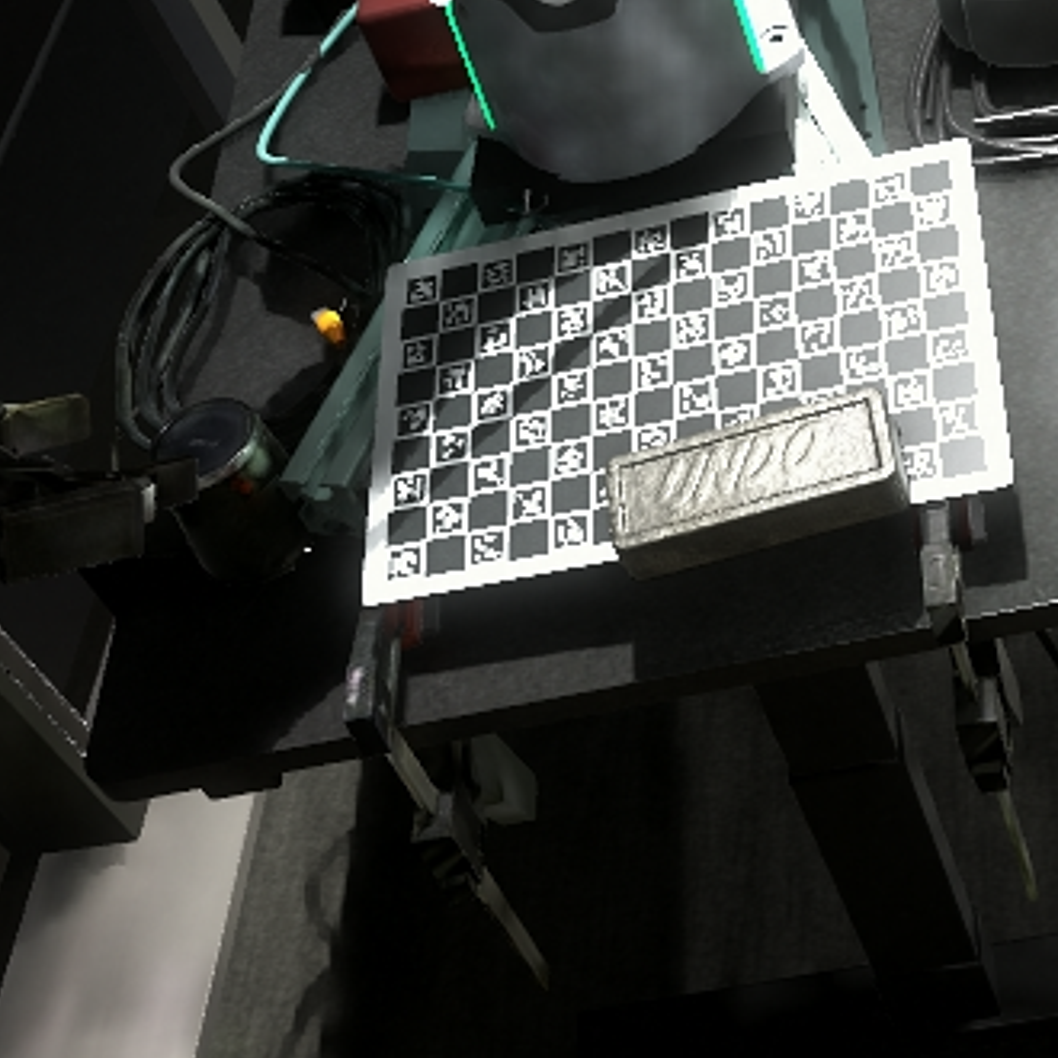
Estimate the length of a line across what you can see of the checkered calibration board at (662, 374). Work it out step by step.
True size ≈ 29.9 cm
Edges: (375, 428), (989, 313)
Apparent size = √((989 - 375)² + (428 - 313)²) = 625 px
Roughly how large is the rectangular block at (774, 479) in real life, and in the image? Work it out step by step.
True size ≈ 13.0 cm
Edges: (609, 524), (903, 446)
Apparent size = √((903 - 609)² + (524 - 446)²) = 304 px
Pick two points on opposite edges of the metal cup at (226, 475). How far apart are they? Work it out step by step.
True size ≈ 9.3 cm
Edges: (192, 407), (276, 576)
Apparent size = √((276 - 192)² + (576 - 407)²) = 189 px
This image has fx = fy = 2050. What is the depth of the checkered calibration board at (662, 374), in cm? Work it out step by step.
Distance from the camera = focal length × true size / apparent size = 2050 × 29.9 / 625 = 98.1 cm
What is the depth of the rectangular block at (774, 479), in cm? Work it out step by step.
Distance from the camera = focal length × true size / apparent size = 2050 × 13.0 / 304 = 87.7 cm
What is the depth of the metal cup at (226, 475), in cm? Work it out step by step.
Distance from the camera = focal length × true size / apparent size = 2050 × 9.3 / 189 = 100.9 cm
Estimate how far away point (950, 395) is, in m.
0.905
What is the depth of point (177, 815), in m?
1.935
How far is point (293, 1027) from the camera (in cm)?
176.6
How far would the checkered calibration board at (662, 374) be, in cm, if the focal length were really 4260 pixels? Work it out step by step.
Distance from the camera = focal length × true size / apparent size = 4260 × 29.9 / 625 = 203.8 cm
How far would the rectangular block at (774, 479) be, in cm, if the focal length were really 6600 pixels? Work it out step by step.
Distance from the camera = focal length × true size / apparent size = 6600 × 13.0 / 304 = 282.2 cm
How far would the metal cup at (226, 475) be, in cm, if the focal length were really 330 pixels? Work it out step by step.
Distance from the camera = focal length × true size / apparent size = 330 × 9.3 / 189 = 16.2 cm
